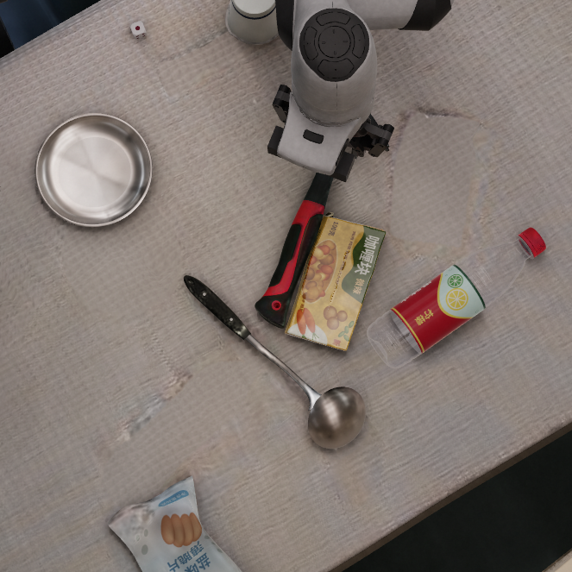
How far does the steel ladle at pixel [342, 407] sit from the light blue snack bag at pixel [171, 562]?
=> ~0.26 m.
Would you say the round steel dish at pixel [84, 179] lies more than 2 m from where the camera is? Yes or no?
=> Yes.
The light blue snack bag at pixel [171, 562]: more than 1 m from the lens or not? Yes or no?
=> Yes.
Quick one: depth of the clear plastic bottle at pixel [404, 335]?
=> ~2.30 m.
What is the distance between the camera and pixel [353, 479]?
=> ~2.33 m.
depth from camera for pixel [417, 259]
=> ~2.38 m.
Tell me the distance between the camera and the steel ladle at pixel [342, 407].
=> ~2.31 m.
